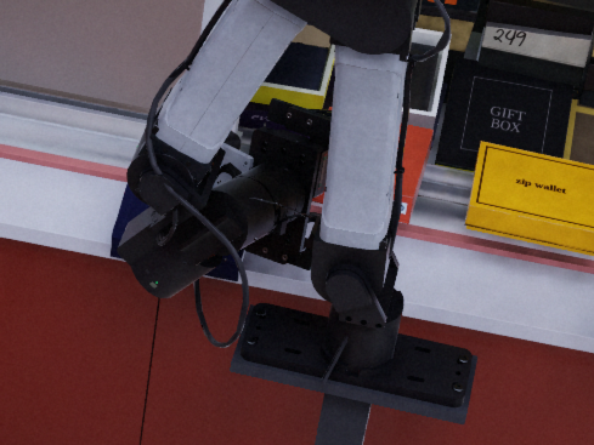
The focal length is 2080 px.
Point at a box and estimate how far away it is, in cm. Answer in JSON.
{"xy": [514, 35], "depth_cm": 208.0}
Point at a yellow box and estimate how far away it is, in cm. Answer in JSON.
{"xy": [543, 215], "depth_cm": 194.0}
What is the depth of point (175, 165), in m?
1.699
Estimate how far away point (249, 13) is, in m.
1.609
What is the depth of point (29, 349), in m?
2.020
